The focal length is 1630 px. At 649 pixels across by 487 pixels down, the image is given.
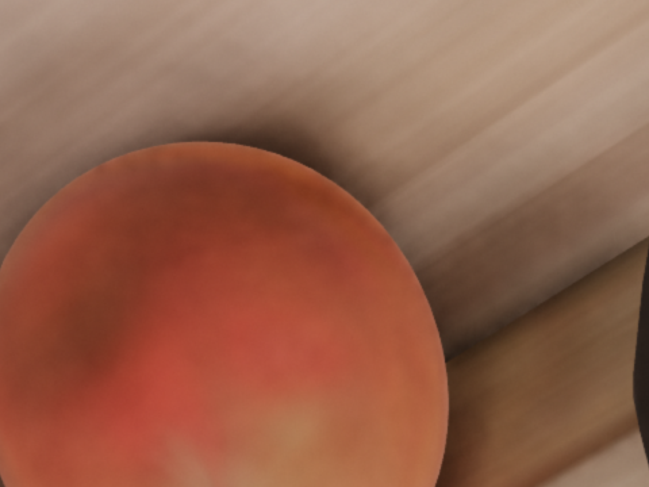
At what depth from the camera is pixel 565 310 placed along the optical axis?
203mm

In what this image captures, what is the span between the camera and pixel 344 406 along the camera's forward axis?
167mm

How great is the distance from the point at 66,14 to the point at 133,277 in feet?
0.13

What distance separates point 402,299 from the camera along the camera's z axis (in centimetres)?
17.5

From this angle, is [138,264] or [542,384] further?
[542,384]

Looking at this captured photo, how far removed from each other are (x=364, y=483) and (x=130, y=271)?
3.3 centimetres

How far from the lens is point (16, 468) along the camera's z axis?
0.17 metres

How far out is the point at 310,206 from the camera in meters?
0.17

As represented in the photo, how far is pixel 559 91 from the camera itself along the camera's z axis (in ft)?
0.64

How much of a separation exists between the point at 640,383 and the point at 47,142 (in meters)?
0.09

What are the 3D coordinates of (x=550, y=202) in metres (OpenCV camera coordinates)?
(0.028, -0.005, 0.201)

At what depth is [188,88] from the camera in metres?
0.19

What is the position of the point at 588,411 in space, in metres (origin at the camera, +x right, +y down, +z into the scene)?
(0.030, 0.019, 0.184)

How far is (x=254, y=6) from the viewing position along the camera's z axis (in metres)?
0.19

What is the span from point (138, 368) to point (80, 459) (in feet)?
0.04
